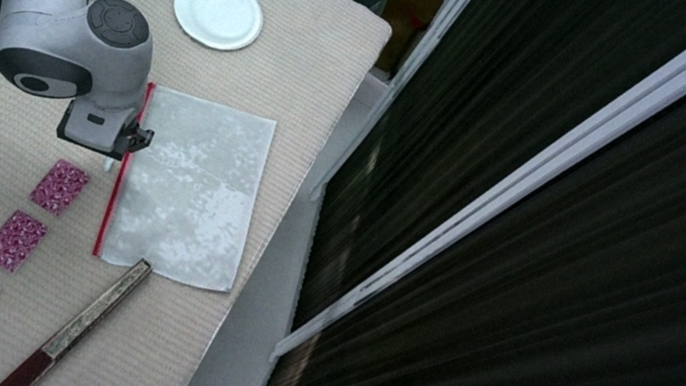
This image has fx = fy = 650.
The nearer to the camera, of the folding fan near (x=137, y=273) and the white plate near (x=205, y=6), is the folding fan.
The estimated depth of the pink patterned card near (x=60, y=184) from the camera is 102.8 centimeters.
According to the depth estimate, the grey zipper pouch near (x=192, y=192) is 109.9 centimeters from the camera.
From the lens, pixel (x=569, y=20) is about 82.5 centimeters away.
